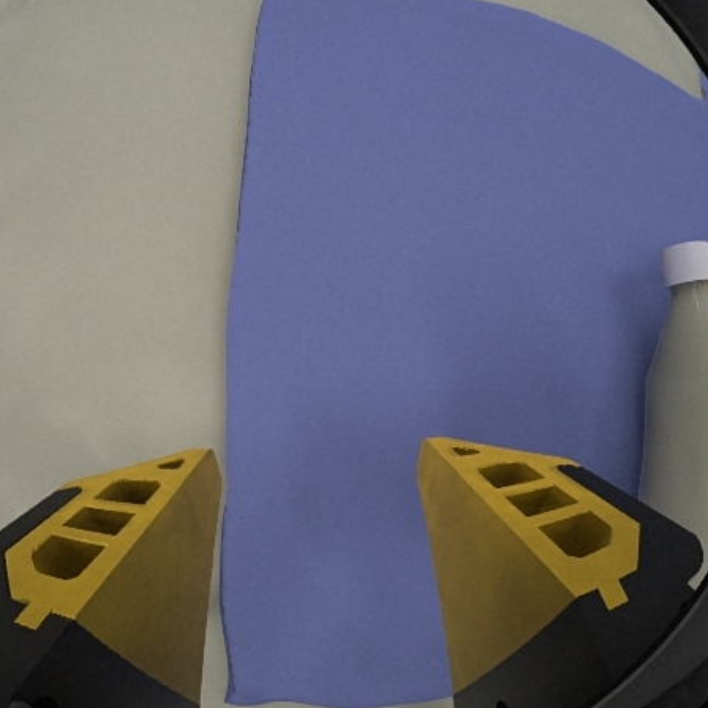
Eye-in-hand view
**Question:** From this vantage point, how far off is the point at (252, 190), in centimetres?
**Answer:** about 16 centimetres

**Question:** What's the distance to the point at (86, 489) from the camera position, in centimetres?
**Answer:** about 6 centimetres

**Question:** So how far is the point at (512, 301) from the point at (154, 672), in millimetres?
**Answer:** about 191 millimetres

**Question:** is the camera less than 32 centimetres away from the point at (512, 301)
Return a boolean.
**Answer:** true

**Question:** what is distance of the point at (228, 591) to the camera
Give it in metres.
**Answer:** about 0.16 metres

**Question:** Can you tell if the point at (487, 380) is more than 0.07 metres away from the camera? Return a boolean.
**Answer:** true

